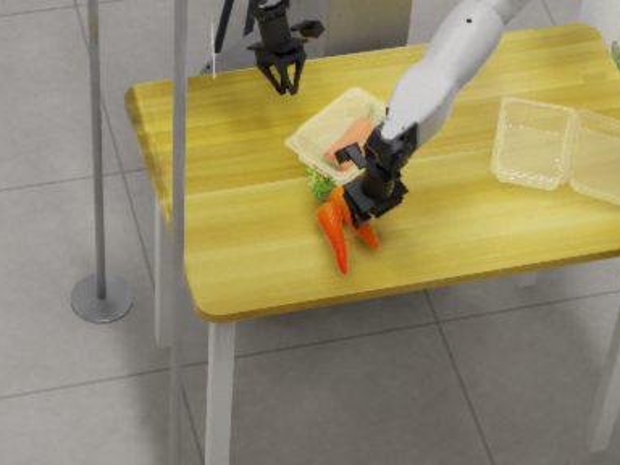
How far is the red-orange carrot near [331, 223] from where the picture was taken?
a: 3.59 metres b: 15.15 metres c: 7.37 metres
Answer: a: 3.59 metres
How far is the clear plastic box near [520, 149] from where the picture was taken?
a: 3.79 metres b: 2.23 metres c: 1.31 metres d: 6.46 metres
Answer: a: 3.79 metres
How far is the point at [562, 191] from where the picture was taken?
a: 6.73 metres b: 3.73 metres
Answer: b: 3.73 metres
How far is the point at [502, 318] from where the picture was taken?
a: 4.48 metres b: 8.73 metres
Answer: a: 4.48 metres
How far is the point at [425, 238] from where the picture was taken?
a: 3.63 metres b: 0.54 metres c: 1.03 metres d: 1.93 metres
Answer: a: 3.63 metres
